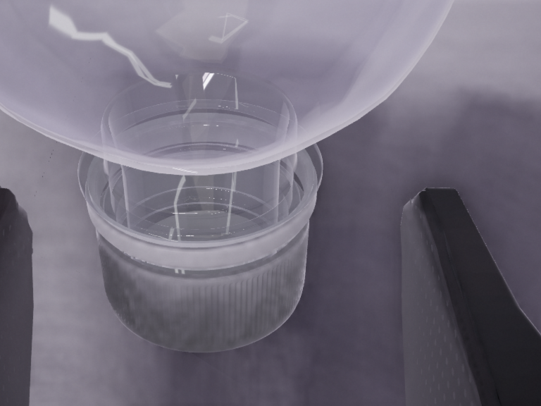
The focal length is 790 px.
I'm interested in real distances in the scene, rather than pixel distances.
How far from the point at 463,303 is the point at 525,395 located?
13 mm

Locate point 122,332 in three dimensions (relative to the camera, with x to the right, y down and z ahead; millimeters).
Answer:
(-33, 29, 178)

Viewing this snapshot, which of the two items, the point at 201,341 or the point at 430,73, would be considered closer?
the point at 201,341

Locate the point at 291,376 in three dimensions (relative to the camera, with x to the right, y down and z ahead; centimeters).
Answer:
(0.5, 3.9, 17.7)

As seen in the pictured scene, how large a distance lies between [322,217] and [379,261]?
0.015 meters

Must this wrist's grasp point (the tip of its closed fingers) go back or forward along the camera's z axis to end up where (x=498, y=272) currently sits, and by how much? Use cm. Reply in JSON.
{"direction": "back", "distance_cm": 2.2}

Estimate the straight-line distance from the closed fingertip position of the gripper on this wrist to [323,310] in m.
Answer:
0.048

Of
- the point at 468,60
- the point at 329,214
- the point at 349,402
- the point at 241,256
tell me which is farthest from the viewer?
the point at 349,402

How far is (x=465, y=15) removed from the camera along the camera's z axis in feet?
0.407

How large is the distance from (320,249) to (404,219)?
0.038 meters

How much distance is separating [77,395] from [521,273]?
0.359 ft

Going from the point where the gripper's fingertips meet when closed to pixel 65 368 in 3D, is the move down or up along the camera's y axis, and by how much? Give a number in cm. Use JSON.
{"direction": "down", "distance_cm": 3.4}

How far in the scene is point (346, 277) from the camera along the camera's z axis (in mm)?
158

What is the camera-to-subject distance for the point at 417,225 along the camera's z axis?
0.112 metres

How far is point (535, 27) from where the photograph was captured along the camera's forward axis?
0.123 metres

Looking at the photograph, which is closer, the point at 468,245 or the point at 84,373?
the point at 468,245

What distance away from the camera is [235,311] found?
106mm

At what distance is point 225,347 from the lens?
11.0cm

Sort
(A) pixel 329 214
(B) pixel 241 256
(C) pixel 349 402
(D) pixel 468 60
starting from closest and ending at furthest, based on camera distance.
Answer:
(B) pixel 241 256
(D) pixel 468 60
(A) pixel 329 214
(C) pixel 349 402

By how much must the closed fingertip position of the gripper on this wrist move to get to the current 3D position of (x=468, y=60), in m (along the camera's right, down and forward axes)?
(0.040, -0.029, 0.004)

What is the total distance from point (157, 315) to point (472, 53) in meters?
0.065

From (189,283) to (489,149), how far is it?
0.062m

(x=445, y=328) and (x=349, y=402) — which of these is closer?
(x=445, y=328)

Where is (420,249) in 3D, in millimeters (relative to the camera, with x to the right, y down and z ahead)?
(21, 6, 110)

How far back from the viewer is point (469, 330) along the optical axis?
0.310 ft

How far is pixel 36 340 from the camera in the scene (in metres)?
0.184

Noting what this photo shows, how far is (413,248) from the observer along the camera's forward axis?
4.50 inches
